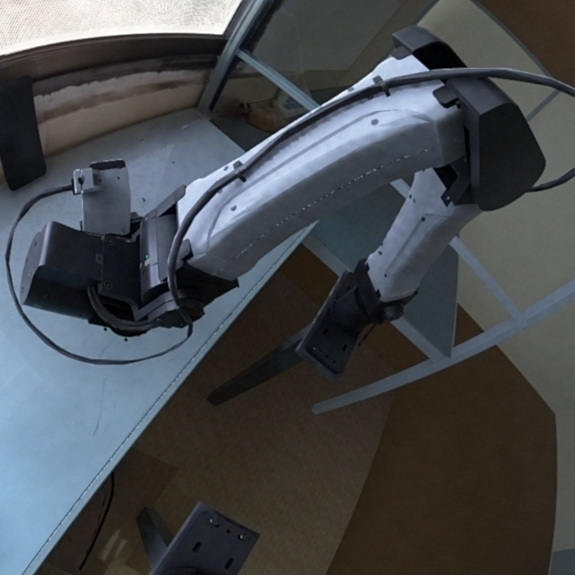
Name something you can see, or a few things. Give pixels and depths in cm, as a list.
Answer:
- black phone (15, 142): 29.2 cm

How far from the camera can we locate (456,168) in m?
0.190

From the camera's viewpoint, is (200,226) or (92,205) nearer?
(200,226)

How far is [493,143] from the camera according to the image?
0.126 m

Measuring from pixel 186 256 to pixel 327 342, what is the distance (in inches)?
12.74

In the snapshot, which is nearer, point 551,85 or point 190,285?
point 551,85

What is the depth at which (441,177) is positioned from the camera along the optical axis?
214 millimetres

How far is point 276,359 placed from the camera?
0.657 metres

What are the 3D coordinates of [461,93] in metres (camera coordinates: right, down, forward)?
(0.081, -0.091, 0.112)

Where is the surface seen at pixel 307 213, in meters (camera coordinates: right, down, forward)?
(0.012, -0.045, 0.187)

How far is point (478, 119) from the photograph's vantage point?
0.357 feet

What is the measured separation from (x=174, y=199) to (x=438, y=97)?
17.8cm

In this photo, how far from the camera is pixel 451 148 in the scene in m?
0.146

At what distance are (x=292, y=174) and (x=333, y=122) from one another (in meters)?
0.037

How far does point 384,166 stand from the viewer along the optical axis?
16.0 centimetres

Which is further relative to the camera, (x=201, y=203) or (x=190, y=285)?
(x=190, y=285)

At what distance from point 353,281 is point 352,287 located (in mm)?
14

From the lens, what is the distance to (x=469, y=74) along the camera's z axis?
10.7 cm
